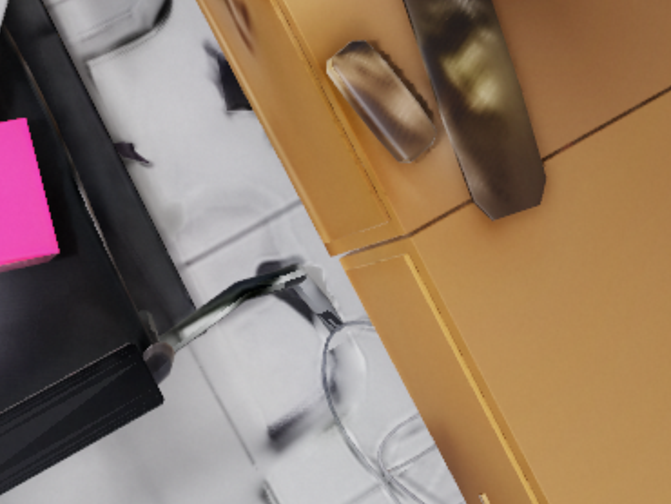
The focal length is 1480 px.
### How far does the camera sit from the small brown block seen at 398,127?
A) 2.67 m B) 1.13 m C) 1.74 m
B)

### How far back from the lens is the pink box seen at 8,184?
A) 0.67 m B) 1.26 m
B)

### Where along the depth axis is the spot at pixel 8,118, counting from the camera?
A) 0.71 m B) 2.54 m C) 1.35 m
C)

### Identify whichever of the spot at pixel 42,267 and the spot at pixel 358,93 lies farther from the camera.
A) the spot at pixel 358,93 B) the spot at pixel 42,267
B)

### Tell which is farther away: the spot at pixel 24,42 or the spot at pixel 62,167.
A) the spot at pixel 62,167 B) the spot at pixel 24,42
B)

